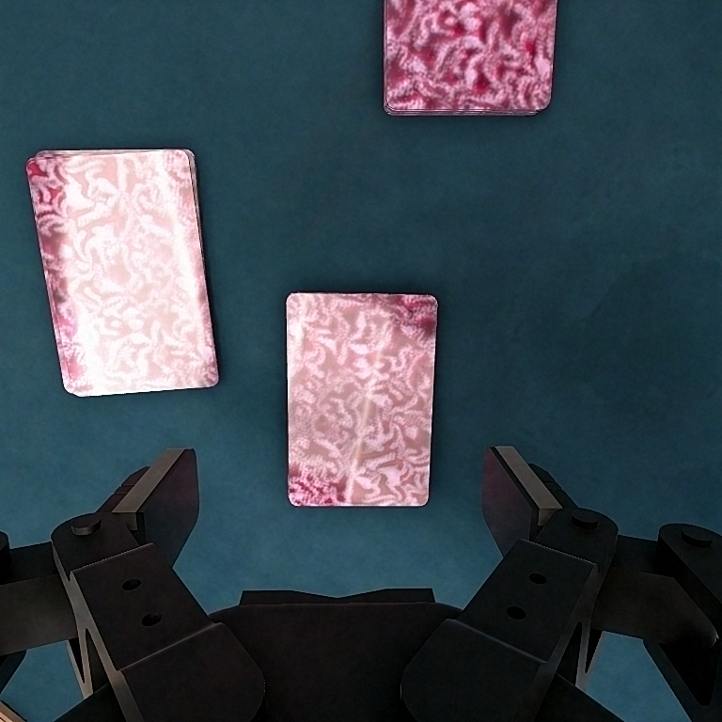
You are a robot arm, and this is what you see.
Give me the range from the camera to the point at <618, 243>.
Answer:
19.8 centimetres
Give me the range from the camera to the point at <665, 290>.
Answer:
20.3 centimetres
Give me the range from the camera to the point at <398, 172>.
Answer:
19.1 centimetres
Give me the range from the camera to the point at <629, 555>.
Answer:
10.0 centimetres
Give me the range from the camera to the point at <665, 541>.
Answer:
9.5 centimetres
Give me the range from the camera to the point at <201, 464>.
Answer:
21.3 centimetres
